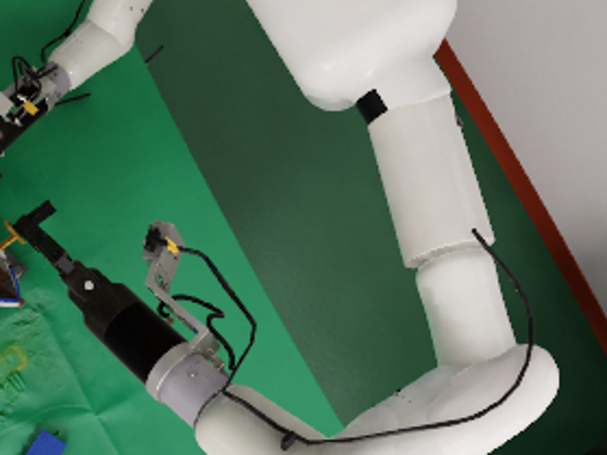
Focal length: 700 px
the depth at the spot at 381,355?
2036 mm
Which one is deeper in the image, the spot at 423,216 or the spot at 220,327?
the spot at 220,327
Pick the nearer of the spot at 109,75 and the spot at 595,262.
the spot at 109,75
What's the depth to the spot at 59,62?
1024 mm
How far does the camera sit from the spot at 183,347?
643 mm
